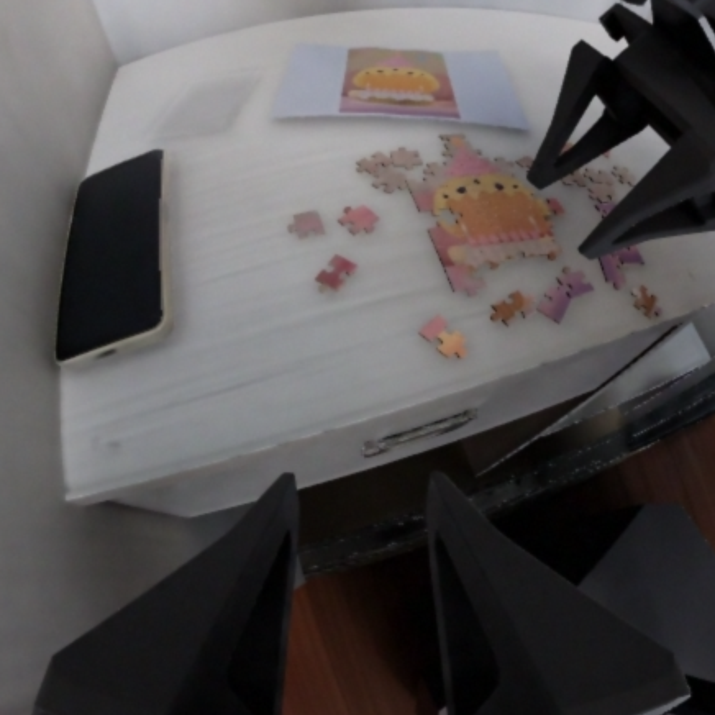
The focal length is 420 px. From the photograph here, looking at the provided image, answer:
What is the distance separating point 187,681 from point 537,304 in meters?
0.23

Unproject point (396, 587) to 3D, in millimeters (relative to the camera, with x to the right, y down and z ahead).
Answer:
(76, 467, 765)

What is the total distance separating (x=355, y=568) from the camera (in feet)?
2.57

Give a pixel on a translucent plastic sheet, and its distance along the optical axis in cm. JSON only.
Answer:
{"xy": [215, 95], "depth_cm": 31.6}

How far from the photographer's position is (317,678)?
0.68m

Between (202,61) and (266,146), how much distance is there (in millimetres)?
211

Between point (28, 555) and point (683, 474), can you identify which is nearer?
point (28, 555)

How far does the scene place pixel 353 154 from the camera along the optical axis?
274 mm

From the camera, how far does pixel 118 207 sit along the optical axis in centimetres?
24.3

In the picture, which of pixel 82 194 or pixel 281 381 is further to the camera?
pixel 82 194

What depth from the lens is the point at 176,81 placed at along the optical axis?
34.2cm

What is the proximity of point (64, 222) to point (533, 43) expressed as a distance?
529mm

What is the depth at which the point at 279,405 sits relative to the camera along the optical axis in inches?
7.78

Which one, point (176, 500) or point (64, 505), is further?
point (176, 500)

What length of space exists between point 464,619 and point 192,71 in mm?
492

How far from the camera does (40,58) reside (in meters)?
0.20

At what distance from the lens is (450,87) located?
12.42 inches

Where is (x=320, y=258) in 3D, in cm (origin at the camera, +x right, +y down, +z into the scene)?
(-2.1, -5.6, 23.4)

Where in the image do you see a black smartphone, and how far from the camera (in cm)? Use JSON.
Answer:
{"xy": [113, 230], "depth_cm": 23.4}
